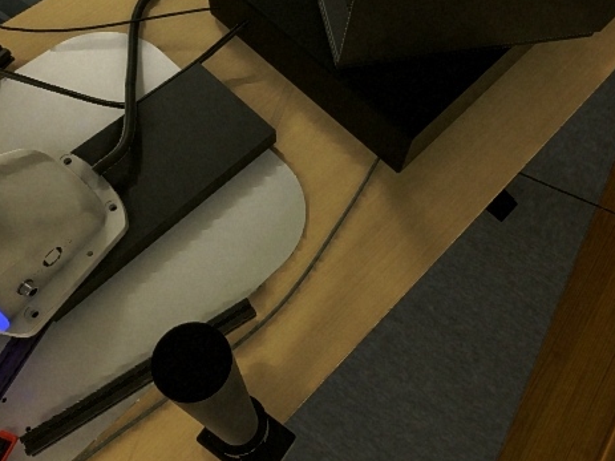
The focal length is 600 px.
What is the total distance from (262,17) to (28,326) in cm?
43.4

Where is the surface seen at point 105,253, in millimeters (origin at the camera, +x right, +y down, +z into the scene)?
(-215, 23, 656)

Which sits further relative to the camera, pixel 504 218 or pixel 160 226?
pixel 504 218

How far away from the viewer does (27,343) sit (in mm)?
631

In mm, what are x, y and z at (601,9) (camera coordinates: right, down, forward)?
(340, -255, 659)

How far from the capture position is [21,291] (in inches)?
23.52

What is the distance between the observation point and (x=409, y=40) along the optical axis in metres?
0.65

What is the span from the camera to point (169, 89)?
2.442 feet

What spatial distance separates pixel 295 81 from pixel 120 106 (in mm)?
221

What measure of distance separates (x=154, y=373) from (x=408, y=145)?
0.52 m

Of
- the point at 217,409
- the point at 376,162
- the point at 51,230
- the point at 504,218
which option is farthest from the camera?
the point at 504,218

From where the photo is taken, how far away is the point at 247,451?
430 millimetres

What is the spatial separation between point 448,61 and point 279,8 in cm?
21.8

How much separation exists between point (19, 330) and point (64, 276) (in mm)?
64

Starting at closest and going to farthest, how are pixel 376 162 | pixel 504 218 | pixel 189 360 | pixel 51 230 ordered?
pixel 189 360, pixel 51 230, pixel 376 162, pixel 504 218

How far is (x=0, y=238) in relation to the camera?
0.55 metres

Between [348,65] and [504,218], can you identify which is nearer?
[348,65]

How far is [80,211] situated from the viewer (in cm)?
61.1

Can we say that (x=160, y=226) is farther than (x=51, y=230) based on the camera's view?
Yes

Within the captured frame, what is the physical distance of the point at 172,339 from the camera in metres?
0.22

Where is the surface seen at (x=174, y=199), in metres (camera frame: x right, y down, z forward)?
(-0.150, -0.035, 0.686)

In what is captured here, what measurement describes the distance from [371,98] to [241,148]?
0.17 m

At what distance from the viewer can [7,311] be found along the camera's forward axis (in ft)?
1.99
